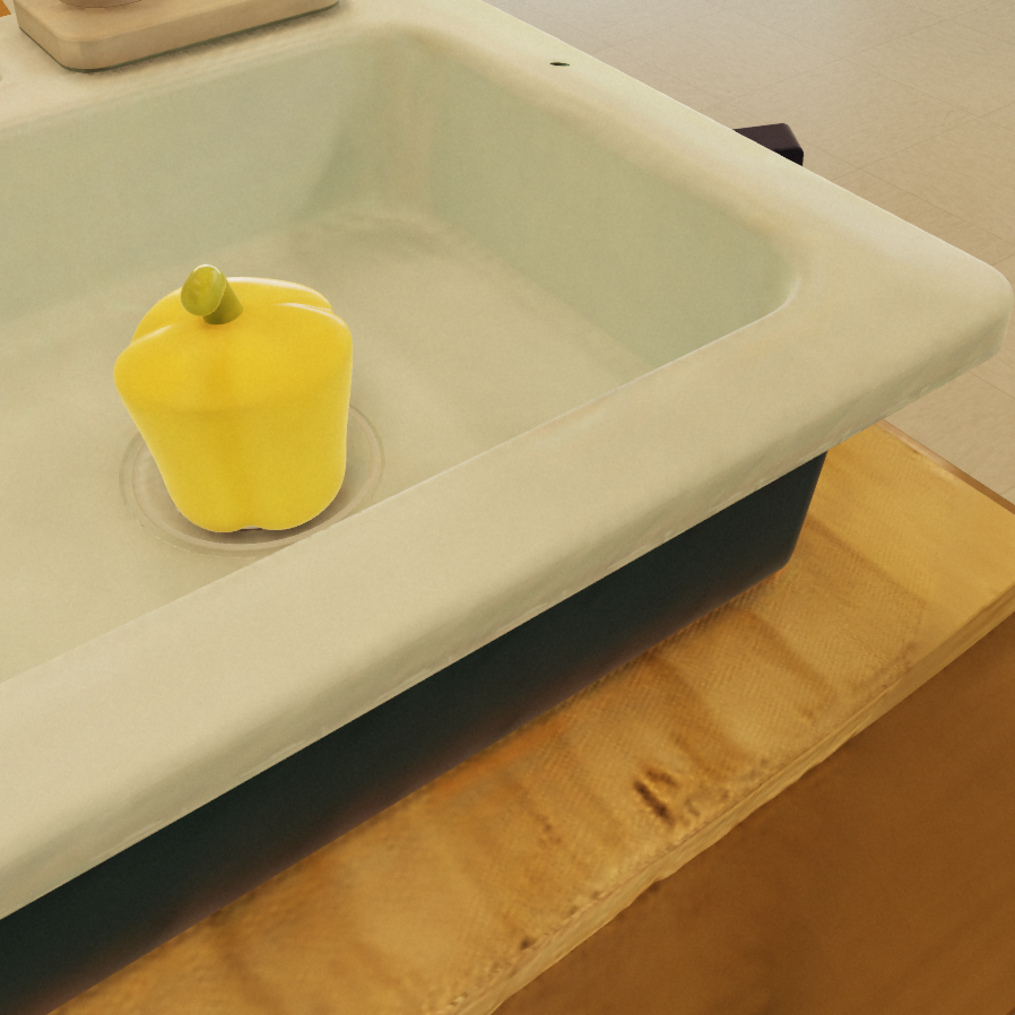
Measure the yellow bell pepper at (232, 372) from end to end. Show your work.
Physical size ~ 5.6 cm
Edge pixels: (221, 532), (239, 277)
Apparent size = sqrt((239 - 221)**2 + (532 - 277)**2) = 256 px
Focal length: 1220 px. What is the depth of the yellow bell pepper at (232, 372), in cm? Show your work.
Depth = focal length * physical size / apparent size = 1220 * 5.6 / 256 = 26.7 cm
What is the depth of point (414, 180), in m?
0.368
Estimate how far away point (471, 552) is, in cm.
18.7
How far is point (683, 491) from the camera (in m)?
0.199
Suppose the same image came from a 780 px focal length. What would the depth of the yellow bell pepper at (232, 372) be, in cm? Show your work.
Depth = focal length * physical size / apparent size = 780 * 5.6 / 256 = 17.1 cm
